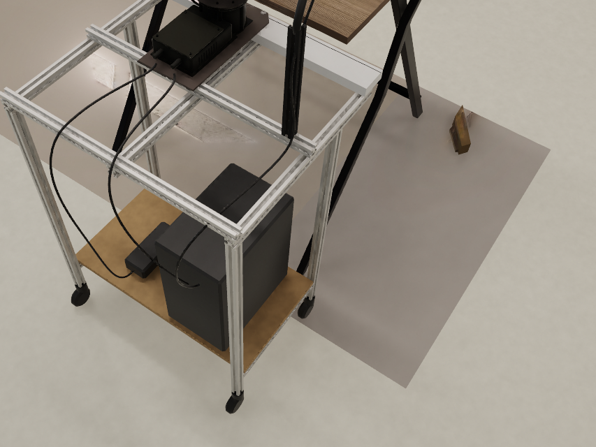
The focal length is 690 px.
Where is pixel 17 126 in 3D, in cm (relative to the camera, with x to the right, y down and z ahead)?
(-49.8, -17.2, 122.1)

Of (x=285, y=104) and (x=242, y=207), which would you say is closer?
(x=285, y=104)

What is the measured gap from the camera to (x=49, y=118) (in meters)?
1.150

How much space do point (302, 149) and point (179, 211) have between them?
64.7cm

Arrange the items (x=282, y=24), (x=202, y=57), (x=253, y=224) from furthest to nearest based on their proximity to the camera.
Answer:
(x=282, y=24)
(x=202, y=57)
(x=253, y=224)

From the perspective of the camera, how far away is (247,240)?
1320 mm

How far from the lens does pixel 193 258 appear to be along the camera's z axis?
129.0 centimetres

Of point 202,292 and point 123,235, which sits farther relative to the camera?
point 123,235

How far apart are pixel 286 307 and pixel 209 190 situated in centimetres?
35.8

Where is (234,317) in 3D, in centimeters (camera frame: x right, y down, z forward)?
(-11.5, 17.0, 124.8)

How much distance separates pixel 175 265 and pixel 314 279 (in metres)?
0.412

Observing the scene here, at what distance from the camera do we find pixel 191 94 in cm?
122.8

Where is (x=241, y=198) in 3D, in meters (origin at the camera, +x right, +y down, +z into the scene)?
(-0.113, -0.049, 1.377)

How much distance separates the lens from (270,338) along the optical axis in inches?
60.49

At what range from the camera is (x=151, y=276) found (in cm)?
160.7

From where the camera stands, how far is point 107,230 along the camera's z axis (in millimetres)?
1673

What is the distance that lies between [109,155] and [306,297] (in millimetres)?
740

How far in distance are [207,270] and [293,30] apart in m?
0.499

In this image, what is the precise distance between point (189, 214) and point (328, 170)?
344 millimetres

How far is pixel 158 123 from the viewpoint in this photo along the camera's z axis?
118.3 centimetres

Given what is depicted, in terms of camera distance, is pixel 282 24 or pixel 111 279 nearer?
pixel 282 24

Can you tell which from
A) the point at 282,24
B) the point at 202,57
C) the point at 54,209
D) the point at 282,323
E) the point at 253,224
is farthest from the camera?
the point at 282,323

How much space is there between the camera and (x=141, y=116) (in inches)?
61.81
